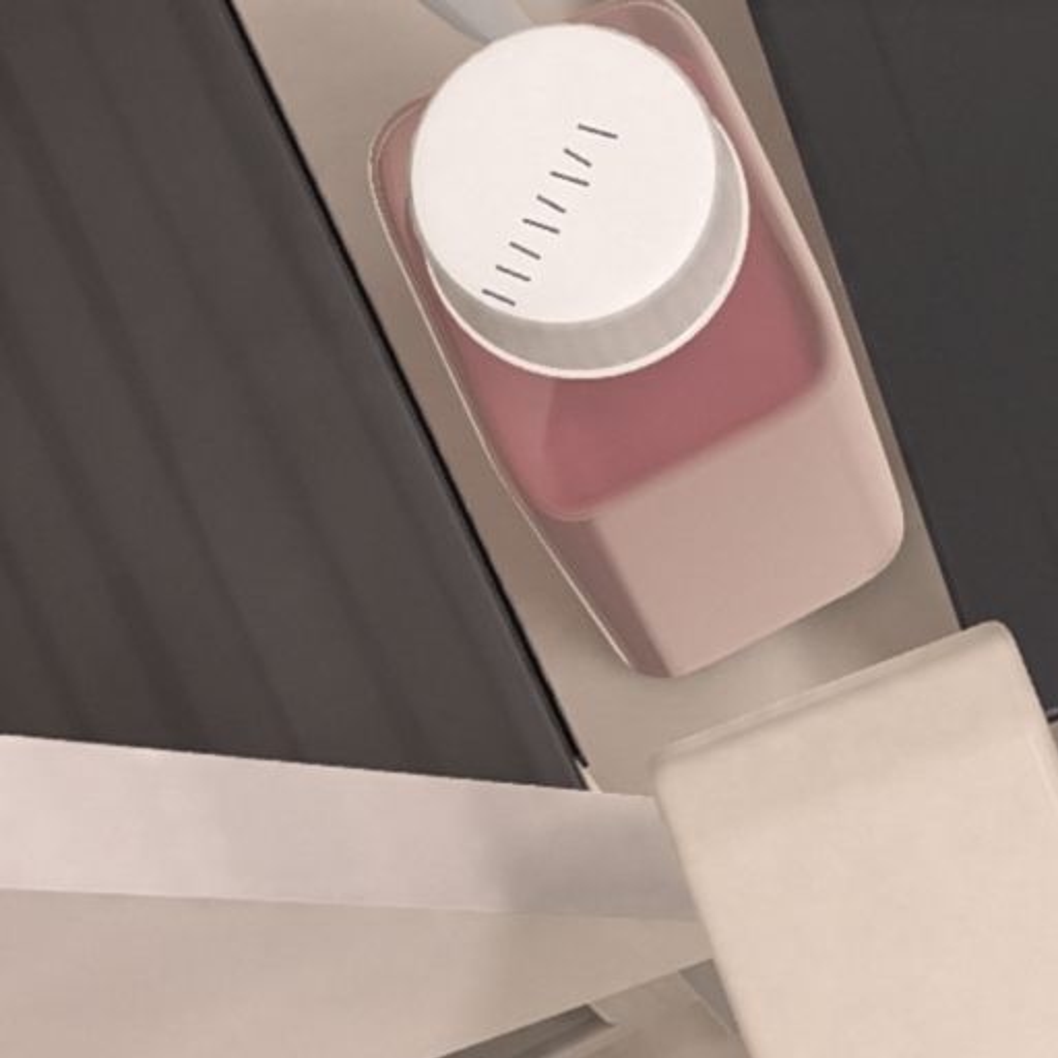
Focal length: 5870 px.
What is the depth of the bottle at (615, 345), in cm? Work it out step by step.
True size ≈ 5.0 cm
Endpoints: (469, 414), (812, 254)
Size in the image = √((812 - 469)² + (414 - 254)²) = 378 px
Distance = focal length × true size / size in the image = 5870 × 5.0 / 378 = 77.6 cm
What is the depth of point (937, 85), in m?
0.757
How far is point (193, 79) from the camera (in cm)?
76.2
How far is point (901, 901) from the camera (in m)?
0.521
